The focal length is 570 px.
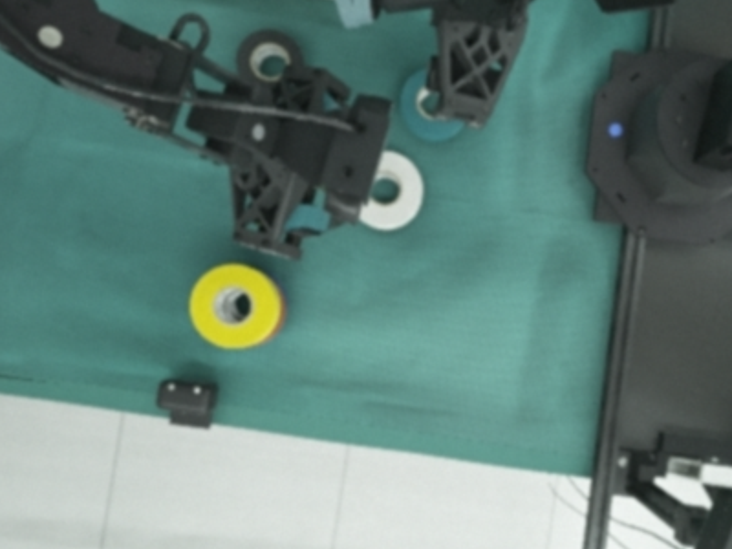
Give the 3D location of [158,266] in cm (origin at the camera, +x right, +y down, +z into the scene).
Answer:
(-20.4, -0.6, 62.9)

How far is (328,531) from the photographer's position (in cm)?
131.5

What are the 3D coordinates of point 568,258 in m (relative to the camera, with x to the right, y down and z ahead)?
(0.220, -0.017, 0.596)

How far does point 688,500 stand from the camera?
124.9 cm

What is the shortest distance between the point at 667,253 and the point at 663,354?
112mm

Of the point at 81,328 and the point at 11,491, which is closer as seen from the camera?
the point at 81,328

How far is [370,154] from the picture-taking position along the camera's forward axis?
1.267 ft

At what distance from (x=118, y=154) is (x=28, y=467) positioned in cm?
103.6

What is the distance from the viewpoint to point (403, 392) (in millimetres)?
600

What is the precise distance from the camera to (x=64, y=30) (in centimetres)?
35.8

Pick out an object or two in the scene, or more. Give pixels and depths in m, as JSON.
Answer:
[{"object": "white tape", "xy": [405, 209], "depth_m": 0.593}, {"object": "yellow tape", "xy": [269, 306], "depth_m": 0.554}]

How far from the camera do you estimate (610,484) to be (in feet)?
1.82

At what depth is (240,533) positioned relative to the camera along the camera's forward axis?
133.1 centimetres

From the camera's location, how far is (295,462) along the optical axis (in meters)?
1.33

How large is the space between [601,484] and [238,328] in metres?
0.40

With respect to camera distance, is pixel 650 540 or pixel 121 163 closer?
pixel 121 163

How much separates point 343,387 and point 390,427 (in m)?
0.07

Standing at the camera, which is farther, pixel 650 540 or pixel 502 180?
pixel 650 540
